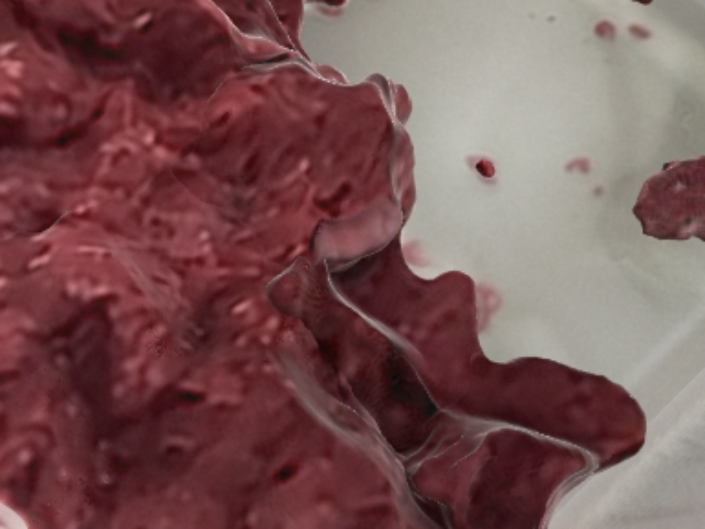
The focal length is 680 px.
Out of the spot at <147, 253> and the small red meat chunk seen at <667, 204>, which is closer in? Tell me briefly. The spot at <147, 253>.
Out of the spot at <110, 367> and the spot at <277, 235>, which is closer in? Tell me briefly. The spot at <110, 367>.
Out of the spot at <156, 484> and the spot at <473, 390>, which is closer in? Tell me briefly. The spot at <156, 484>.
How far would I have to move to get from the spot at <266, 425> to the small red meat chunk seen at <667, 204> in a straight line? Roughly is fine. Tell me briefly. They're about 0.16 meters apart.
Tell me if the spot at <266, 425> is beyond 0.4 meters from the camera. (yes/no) No.
